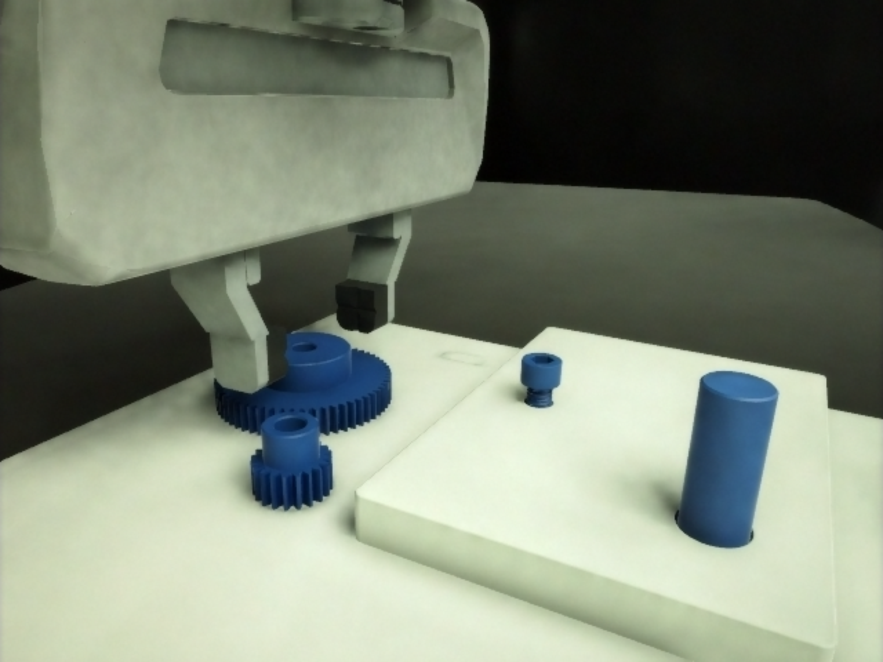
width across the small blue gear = 22mm
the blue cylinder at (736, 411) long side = 39mm
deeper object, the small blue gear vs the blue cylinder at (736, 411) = the small blue gear
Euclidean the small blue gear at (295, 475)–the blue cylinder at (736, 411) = 110mm
